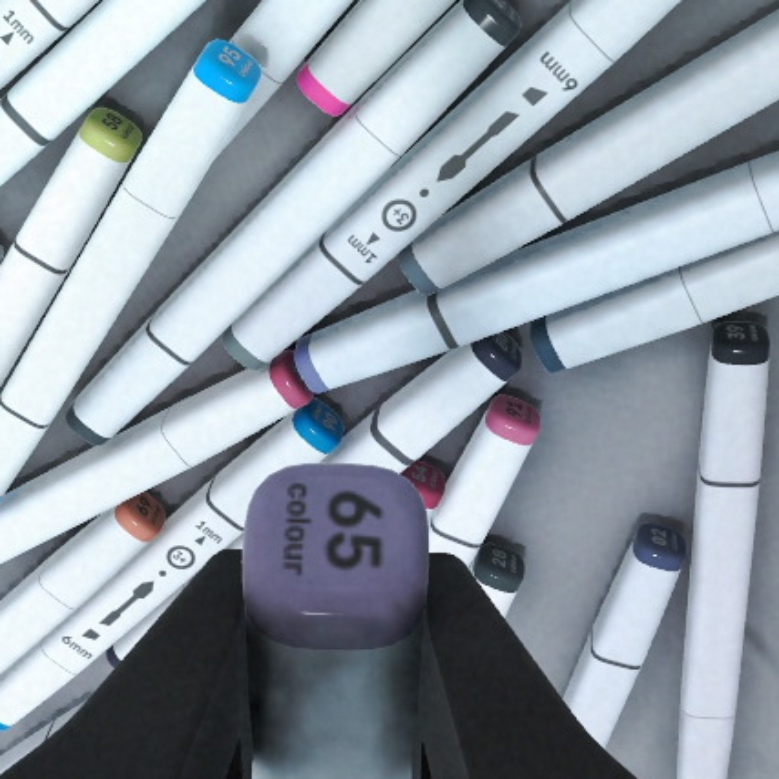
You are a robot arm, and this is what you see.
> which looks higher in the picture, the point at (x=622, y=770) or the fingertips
In the picture, the fingertips appear higher than the point at (x=622, y=770).
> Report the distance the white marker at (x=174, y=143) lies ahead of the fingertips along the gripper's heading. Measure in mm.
Looks like 194 millimeters.
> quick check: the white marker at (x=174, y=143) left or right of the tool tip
Left for the white marker at (x=174, y=143).
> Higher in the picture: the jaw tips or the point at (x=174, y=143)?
In the picture, the point at (x=174, y=143) appears higher than the jaw tips.
